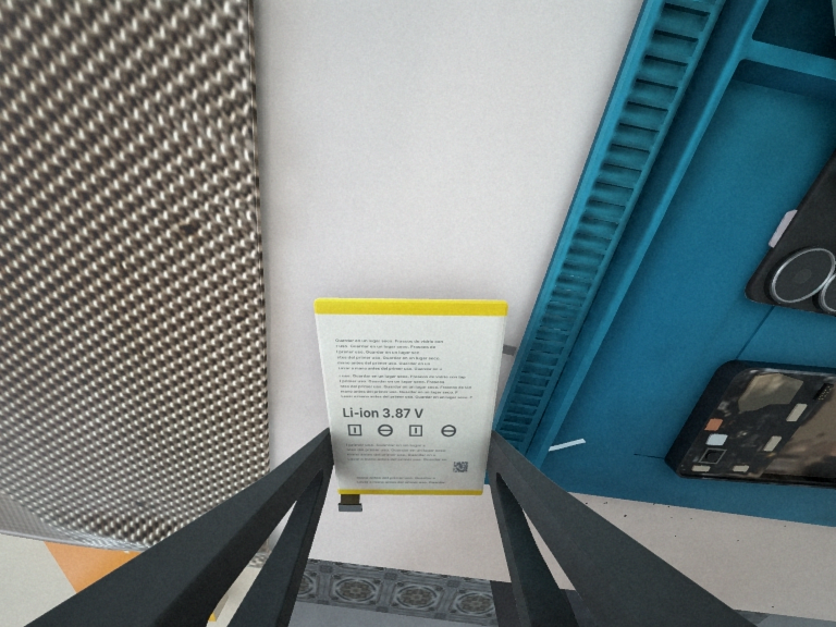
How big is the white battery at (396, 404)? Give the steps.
True size ≈ 6.4 cm
Opposite edges: (326, 404), (495, 404)
Size in pixels = 495 - 326 = 169 px
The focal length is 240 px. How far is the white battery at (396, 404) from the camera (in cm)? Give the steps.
Depth = focal length · true size / size in pixels = 240 · 6.4 / 169 = 9.1 cm
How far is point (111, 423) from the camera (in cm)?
14.2
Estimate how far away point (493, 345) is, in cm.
8.4
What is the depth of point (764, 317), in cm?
11.6
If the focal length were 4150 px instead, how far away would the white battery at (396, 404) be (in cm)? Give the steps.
Depth = focal length · true size / size in pixels = 4150 · 6.4 / 169 = 157.2 cm
